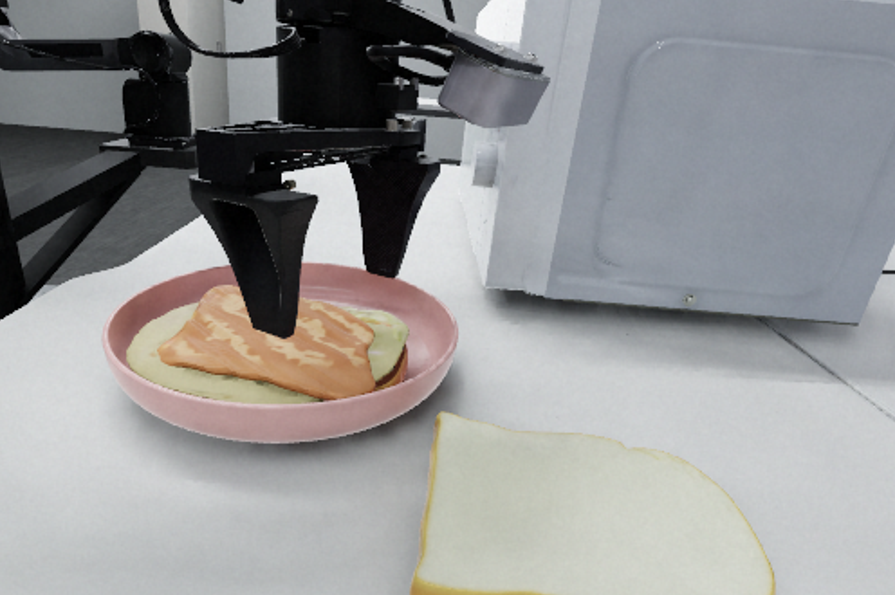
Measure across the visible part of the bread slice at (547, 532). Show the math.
Physical size ≈ 13.1 cm
Opposite edges: (422, 514), (770, 565)
Size in the image = √((770 - 422)² + (565 - 514)²) = 352 px
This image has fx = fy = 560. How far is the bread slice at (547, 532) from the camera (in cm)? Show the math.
Depth = focal length · physical size / size in the image = 560 · 13.1 / 352 = 20.8 cm
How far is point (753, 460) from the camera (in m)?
0.306
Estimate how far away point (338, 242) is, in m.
0.622
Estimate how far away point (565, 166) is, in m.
0.424
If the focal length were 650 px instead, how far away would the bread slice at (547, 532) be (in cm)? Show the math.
Depth = focal length · physical size / size in the image = 650 · 13.1 / 352 = 24.2 cm
